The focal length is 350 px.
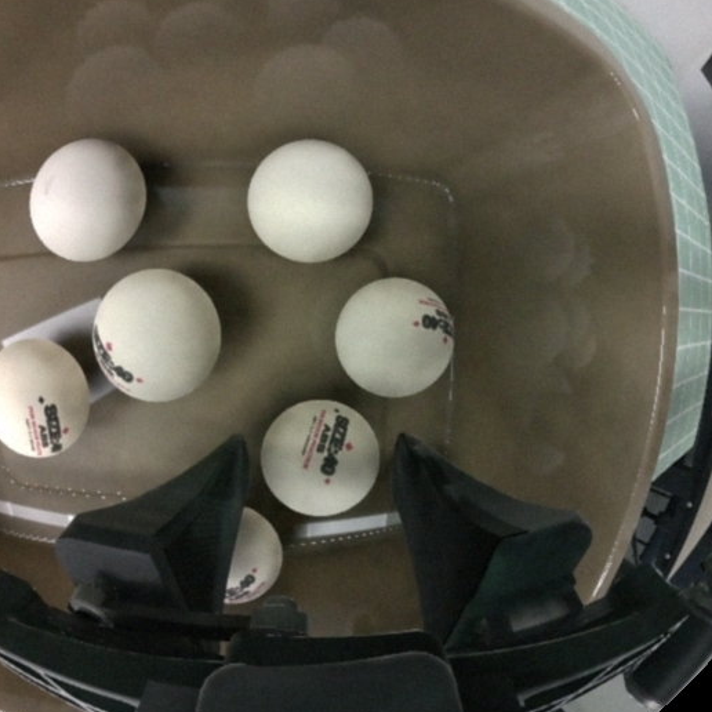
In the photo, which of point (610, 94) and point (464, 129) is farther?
point (464, 129)

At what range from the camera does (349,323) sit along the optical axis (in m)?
0.107

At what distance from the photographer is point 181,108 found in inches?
3.04

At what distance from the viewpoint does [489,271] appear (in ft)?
0.435

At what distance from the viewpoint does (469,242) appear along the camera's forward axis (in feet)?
0.456

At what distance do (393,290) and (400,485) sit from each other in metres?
0.062

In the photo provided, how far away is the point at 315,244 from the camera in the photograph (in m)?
0.096

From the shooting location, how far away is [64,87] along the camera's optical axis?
2.04 inches

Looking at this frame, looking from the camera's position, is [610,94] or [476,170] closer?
[610,94]

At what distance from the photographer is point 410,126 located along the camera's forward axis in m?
0.100

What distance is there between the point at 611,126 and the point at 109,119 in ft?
0.523

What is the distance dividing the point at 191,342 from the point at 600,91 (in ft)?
0.469

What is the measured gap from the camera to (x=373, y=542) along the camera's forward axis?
6.07 inches

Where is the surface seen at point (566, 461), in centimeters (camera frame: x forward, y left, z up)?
(10.7, -7.5, -3.9)

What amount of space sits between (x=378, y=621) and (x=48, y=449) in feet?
0.436

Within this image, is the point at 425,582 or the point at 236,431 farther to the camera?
the point at 236,431

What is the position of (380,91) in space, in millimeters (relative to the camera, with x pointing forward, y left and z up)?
(82, -9, 76)
